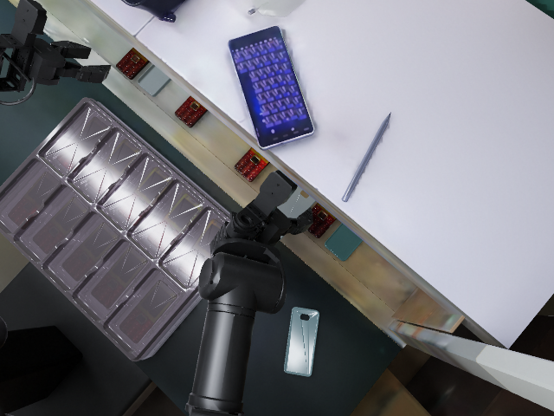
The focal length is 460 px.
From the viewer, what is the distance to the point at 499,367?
1.443ft

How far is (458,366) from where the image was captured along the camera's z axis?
0.636 metres

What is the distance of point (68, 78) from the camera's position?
1133 millimetres

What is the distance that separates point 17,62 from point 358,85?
66.5cm

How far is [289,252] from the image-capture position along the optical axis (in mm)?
1027

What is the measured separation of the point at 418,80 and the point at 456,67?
2.19 inches

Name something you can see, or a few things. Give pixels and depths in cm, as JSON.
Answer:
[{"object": "grey pen", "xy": [371, 149], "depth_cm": 62.7}, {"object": "smartphone", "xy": [270, 57], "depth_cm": 65.6}, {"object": "plastic tray", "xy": [124, 217], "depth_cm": 99.3}, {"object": "translucent phone case", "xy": [299, 337], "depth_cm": 99.1}]

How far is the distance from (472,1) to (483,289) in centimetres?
40.5

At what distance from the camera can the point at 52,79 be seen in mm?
891

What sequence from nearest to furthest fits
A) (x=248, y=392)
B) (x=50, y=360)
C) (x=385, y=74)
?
1. (x=385, y=74)
2. (x=248, y=392)
3. (x=50, y=360)

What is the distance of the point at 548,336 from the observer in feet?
3.664

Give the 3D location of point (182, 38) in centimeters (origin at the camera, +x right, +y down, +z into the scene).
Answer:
(-14.1, -25.2, 68.1)

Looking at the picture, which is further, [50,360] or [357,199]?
[50,360]

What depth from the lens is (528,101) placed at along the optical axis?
63.7 centimetres

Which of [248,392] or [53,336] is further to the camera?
[53,336]

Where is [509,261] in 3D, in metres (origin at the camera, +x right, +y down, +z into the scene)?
(0.297, 0.068, 0.599)

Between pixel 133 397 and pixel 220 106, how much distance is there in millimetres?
1111

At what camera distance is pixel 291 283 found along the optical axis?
1.014 metres
